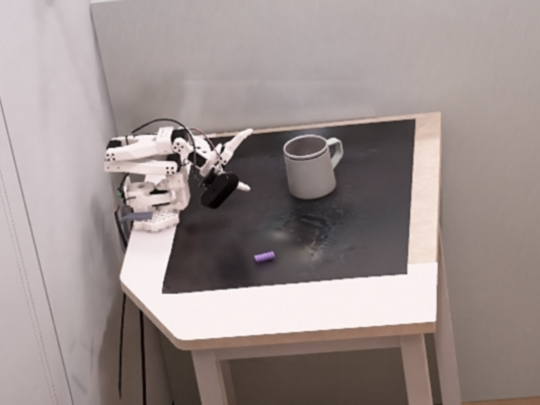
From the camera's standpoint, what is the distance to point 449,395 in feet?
14.397

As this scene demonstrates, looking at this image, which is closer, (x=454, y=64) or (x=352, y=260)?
(x=352, y=260)

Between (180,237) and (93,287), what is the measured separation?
0.211 meters

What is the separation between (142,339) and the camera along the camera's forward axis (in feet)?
12.756

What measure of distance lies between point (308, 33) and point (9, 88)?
0.835 meters

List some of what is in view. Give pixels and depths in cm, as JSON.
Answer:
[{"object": "light grey cup", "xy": [301, 167], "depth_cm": 383.1}]

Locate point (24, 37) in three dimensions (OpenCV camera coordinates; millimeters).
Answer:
(-436, -293, 3535)

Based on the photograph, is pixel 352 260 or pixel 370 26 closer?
pixel 352 260

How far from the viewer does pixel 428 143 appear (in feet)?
13.113

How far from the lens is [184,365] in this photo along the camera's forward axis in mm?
4475

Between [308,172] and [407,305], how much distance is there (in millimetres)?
449

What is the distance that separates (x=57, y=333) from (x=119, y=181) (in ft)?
2.184

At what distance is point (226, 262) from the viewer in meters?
3.708

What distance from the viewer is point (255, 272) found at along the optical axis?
3661 mm

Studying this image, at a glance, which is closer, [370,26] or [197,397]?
[370,26]

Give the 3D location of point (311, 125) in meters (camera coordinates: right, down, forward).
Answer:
(0.086, -0.161, 4.141)

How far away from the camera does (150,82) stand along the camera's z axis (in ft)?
13.521

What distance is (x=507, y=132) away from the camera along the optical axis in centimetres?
412.3
